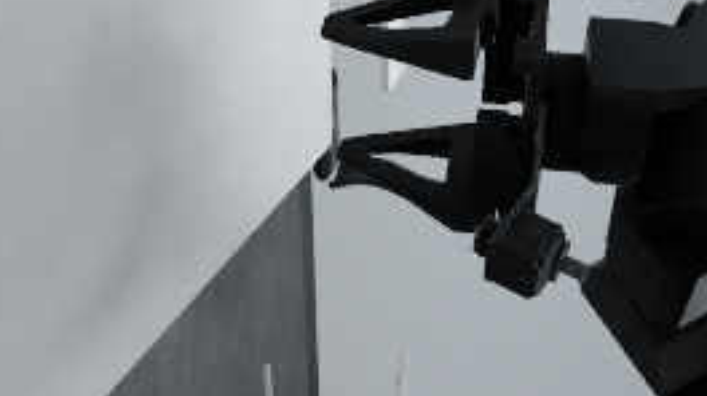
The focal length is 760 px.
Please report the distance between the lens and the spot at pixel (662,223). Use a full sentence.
The image puts the spot at pixel (662,223) at a depth of 46.6 cm.

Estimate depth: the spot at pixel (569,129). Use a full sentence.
The spot at pixel (569,129) has a depth from the camera of 33.5 cm.

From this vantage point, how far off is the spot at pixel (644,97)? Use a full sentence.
The camera sees the spot at pixel (644,97) at a depth of 31.1 cm.

